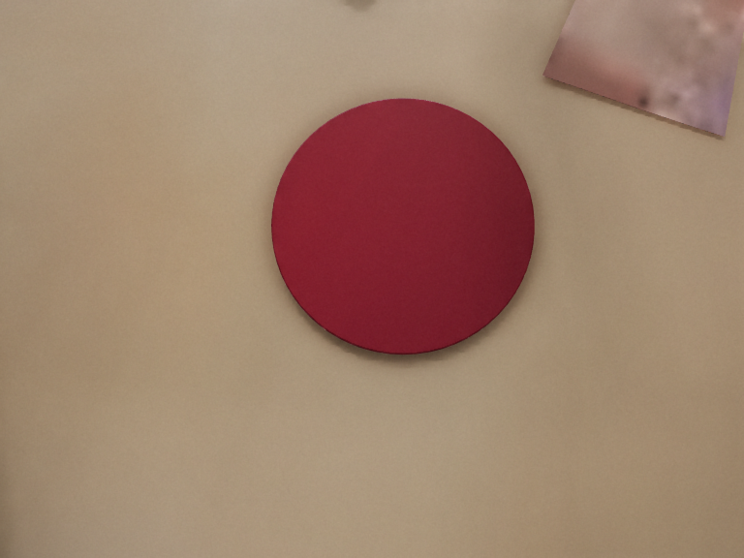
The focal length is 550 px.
the red round coaster at x=394, y=207 how wide
I need it in metres. Round it.
Answer:
about 0.09 m
